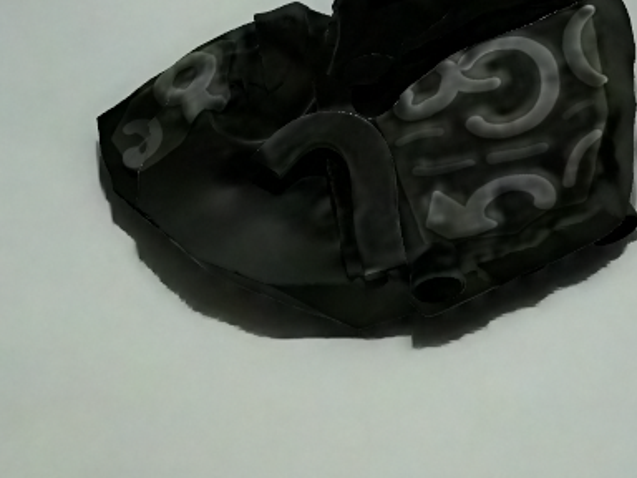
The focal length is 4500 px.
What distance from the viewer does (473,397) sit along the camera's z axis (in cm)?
157.9

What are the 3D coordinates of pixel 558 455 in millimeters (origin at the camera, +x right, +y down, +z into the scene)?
(83, 75, 1550)

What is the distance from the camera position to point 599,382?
1.569 m

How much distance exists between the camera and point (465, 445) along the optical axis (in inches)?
61.58

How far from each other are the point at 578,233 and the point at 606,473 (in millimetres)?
102

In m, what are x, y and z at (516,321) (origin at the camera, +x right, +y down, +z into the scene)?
(0.070, 0.029, 1.601)

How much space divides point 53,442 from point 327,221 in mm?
127

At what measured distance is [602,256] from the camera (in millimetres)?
1612

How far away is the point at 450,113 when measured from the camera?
163.8 cm

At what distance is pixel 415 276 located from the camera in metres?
1.593

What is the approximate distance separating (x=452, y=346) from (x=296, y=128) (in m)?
0.108

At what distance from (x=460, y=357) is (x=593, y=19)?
0.474ft

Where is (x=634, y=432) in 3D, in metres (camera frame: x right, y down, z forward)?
(0.109, 0.066, 1.548)

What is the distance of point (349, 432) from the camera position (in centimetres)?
158.3

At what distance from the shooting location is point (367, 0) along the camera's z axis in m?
1.696

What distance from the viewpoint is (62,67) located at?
176.3 centimetres

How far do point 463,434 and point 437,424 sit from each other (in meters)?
0.012

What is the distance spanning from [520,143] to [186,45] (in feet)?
0.603
